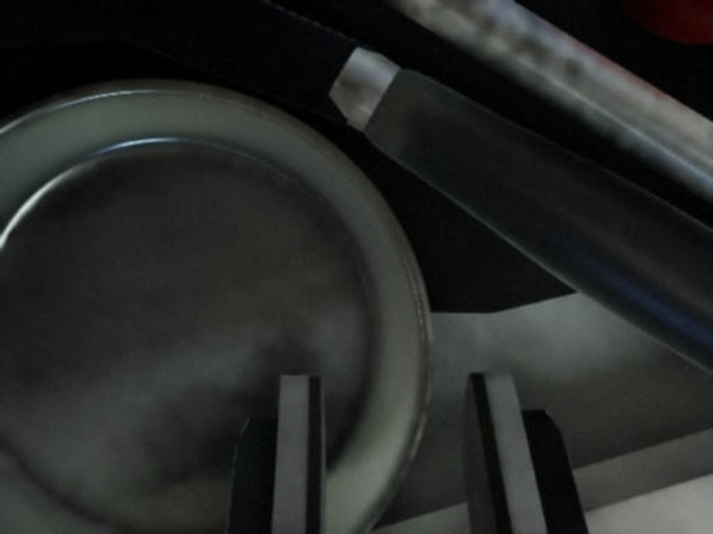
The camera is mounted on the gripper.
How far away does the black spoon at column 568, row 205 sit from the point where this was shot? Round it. Looks like 13 centimeters.
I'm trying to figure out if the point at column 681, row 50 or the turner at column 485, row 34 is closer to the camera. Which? the turner at column 485, row 34
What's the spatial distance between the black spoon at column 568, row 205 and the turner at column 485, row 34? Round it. ~3 centimeters
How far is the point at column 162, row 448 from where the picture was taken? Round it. Close to 16 centimeters.
